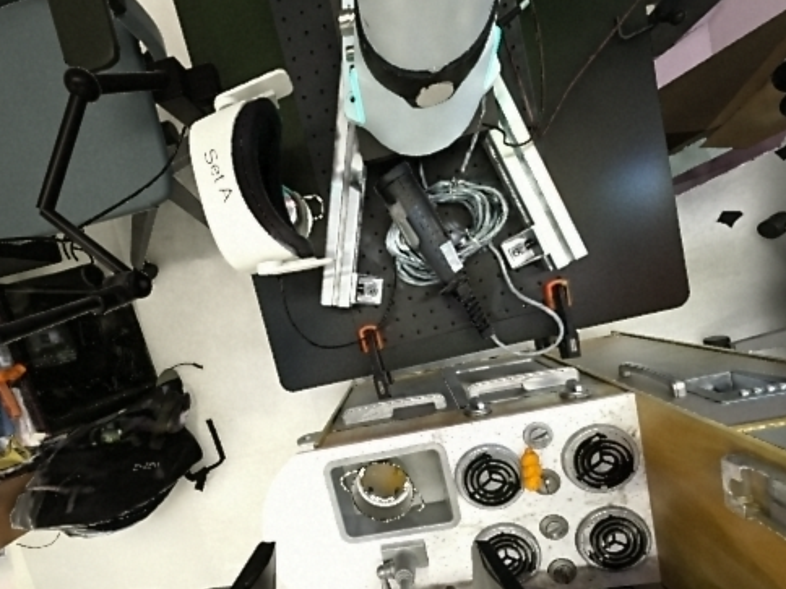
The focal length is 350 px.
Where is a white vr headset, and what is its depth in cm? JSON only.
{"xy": [246, 124], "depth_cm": 35.9}
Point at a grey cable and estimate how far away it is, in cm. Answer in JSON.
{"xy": [439, 190], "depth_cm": 45.7}
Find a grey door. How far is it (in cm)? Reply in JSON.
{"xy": [738, 383], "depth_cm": 62.6}
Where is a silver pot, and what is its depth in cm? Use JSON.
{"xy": [387, 500], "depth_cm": 78.1}
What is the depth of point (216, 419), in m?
1.347
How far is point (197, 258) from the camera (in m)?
1.268
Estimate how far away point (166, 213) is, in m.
1.256
